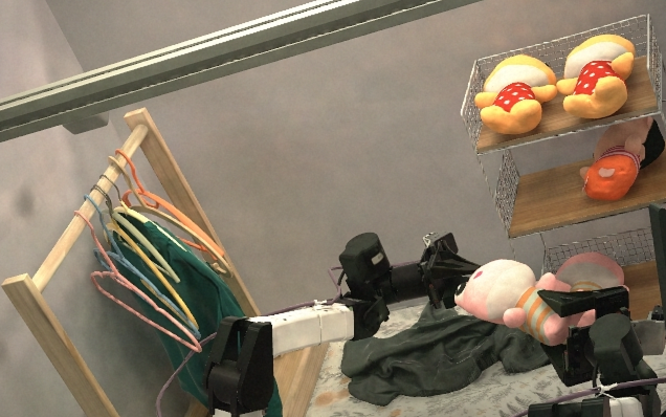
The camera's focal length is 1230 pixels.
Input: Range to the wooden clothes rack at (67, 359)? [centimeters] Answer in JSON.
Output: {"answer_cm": 186}
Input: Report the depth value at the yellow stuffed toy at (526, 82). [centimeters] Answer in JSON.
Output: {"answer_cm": 199}
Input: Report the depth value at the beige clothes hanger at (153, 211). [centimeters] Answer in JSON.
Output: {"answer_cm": 212}
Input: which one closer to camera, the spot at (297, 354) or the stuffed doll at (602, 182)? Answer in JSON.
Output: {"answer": "stuffed doll at (602, 182)"}
